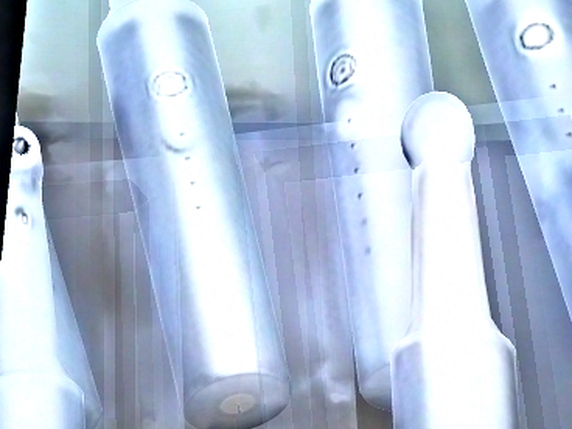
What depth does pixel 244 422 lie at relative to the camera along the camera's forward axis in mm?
876

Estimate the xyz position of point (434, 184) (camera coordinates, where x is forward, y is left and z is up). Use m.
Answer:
(0.852, -0.038, 0.008)

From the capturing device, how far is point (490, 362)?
82.4 centimetres

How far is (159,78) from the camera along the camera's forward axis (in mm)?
910

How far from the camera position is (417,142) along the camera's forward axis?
2.819 ft

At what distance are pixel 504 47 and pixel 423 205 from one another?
0.267 ft

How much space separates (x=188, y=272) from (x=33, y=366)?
0.211 ft

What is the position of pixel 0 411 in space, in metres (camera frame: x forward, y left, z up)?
(0.820, 0.069, -0.048)

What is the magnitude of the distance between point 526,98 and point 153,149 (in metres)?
0.101

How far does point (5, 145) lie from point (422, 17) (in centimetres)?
41.7

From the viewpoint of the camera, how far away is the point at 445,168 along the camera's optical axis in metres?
0.854

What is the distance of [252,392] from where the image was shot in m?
0.865

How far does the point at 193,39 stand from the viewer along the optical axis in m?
0.921

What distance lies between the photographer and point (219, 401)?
0.866m

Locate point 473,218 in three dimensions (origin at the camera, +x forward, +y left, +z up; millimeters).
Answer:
(851, -47, -1)

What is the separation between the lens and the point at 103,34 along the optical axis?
930 mm
